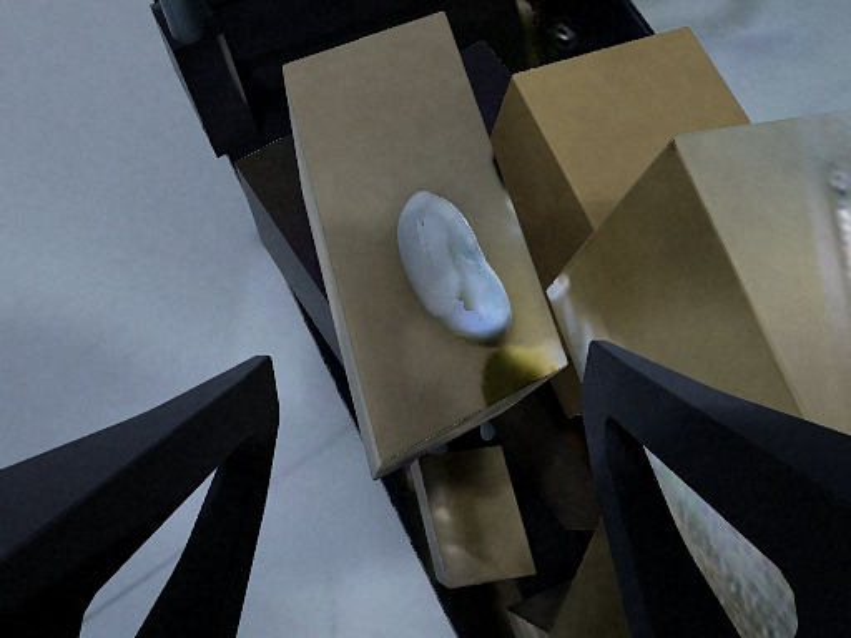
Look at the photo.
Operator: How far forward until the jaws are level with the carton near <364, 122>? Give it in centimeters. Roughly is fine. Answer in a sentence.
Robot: The gripper's remaining advance to be level with the carton near <364, 122> is 16 centimeters.
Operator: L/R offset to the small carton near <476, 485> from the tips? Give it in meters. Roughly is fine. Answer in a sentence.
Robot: The left/right displacement of the small carton near <476, 485> relative to the tool tip is 0.03 meters right.
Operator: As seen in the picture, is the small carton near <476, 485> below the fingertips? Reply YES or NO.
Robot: YES.
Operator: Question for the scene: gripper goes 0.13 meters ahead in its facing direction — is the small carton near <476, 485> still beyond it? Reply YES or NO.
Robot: YES.
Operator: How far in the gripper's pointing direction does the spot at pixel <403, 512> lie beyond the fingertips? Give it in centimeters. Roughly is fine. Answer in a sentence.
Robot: The axial distance from the jaws to the spot at pixel <403, 512> is 18 centimeters.
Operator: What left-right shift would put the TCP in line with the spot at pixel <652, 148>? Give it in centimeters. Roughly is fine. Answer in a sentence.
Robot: The left-right offset of the spot at pixel <652, 148> with respect to the end effector is 9 centimeters right.
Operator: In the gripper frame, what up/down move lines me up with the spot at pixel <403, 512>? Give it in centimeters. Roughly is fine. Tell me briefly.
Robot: It's 24 centimeters down.
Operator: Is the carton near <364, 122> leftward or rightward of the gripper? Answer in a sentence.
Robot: The lateral correction needed for the carton near <364, 122> is to the left.
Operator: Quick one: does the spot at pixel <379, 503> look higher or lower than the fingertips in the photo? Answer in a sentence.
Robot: The spot at pixel <379, 503> is lower in the photo.
